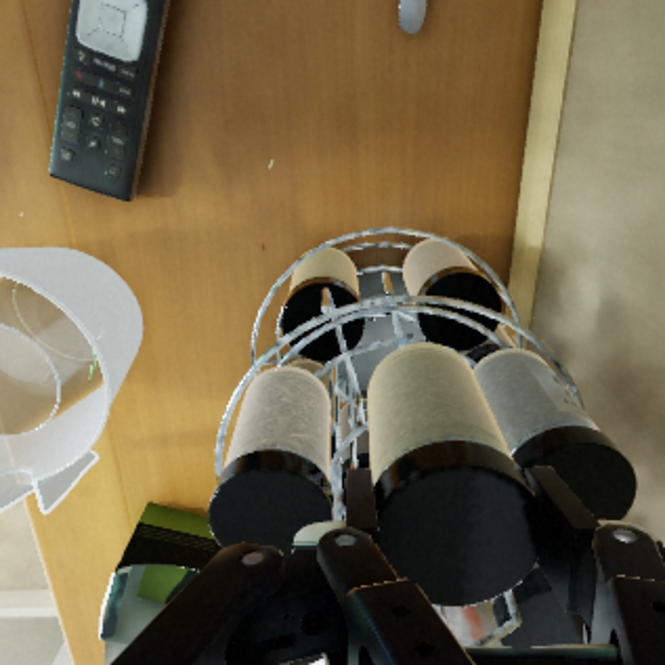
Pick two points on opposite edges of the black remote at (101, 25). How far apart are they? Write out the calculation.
True size: about 5.0 cm
Edges: (69, 20), (163, 37)
Apparent size = sqrt((163 - 69)^2 + (37 - 20)^2) = 96 px
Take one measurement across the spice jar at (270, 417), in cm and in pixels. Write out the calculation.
True size: about 3.9 cm
Edges: (239, 414), (328, 425)
Apparent size = sqrt((328 - 239)^2 + (425 - 414)^2) = 90 px
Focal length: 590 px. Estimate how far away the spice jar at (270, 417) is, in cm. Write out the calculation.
Depth = focal length * true size / apparent size = 590 * 3.9 / 90 = 25.6 cm
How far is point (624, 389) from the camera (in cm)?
27.9
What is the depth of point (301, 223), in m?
0.40
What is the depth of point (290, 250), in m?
0.41
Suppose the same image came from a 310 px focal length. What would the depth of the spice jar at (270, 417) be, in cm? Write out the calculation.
Depth = focal length * true size / apparent size = 310 * 3.9 / 90 = 13.4 cm
